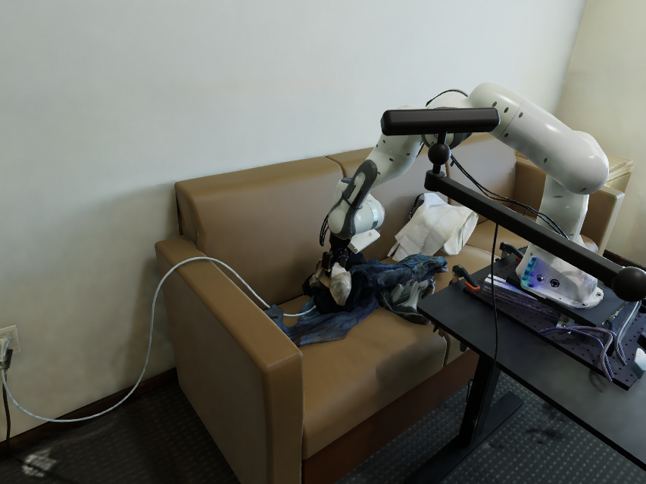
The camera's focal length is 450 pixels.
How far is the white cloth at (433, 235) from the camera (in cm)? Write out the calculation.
True size: about 25.7 cm
Opposite edges: (410, 219), (458, 253)
Apparent size = sqrt((458 - 410)^2 + (253 - 219)^2) = 59 px
Distance from the camera = focal length * true size / apparent size = 450 * 25.7 / 59 = 196.0 cm
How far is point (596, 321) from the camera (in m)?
1.086
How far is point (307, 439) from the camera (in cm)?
121.8
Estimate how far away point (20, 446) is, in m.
1.497
